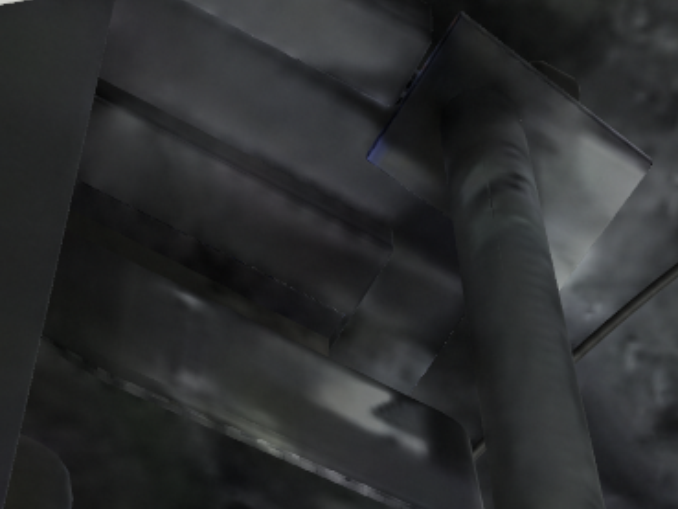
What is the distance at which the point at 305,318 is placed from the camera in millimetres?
1046

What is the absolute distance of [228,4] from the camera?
0.992 metres

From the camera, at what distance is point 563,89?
106.3 centimetres

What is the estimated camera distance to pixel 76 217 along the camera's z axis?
101.4 cm
